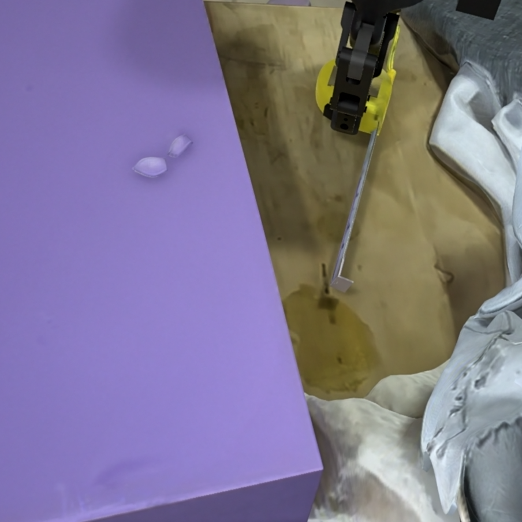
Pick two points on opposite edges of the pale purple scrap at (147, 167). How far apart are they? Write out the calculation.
Actual size ~ 1.7 cm
Edge pixels: (132, 167), (167, 167)
Size in pixels = 167 - 132 = 35 px
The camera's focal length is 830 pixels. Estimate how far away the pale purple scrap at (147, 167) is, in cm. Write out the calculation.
Depth = focal length * actual size / size in pixels = 830 * 1.7 / 35 = 40.3 cm
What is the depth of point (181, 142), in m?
0.434
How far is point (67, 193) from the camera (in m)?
0.409
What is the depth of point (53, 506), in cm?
32.3
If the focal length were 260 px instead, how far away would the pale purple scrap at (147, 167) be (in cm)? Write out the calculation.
Depth = focal length * actual size / size in pixels = 260 * 1.7 / 35 = 12.6 cm
